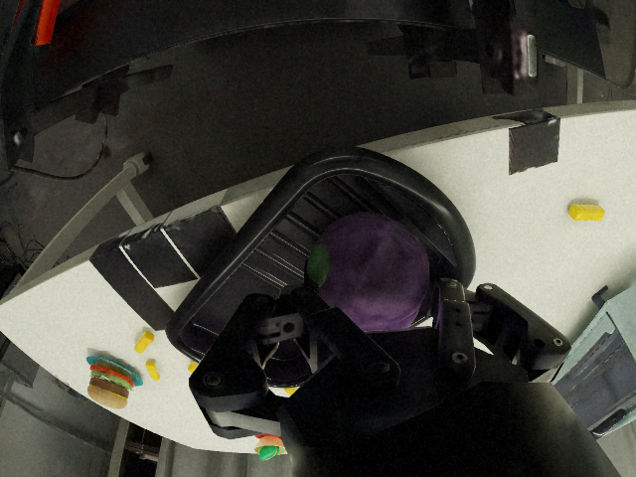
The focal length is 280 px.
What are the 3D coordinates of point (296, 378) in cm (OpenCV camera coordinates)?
(-2.2, 14.3, 26.1)

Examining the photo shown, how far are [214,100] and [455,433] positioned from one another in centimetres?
98.3

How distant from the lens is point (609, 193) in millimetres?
161

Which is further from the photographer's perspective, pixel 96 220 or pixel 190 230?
pixel 96 220

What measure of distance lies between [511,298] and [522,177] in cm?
10.2

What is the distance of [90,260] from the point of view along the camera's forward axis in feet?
0.624

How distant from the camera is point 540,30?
0.092m

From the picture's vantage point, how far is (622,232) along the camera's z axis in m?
0.193

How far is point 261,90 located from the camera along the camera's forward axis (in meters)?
0.798

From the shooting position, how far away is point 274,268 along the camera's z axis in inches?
7.68

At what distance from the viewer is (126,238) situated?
0.606 ft

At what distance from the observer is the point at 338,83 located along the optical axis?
2.605 feet

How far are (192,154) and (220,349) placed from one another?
39.23 inches

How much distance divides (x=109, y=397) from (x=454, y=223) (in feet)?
1.493

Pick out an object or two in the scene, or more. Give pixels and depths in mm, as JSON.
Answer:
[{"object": "yellow fry", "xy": [579, 211], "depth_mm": 158}, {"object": "toy hamburger", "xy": [97, 396], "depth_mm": 262}]

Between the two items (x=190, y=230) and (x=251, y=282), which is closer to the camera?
(x=190, y=230)

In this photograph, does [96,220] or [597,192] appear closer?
[597,192]

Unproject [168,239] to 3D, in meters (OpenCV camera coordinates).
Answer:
(-0.107, 0.001, 0.180)
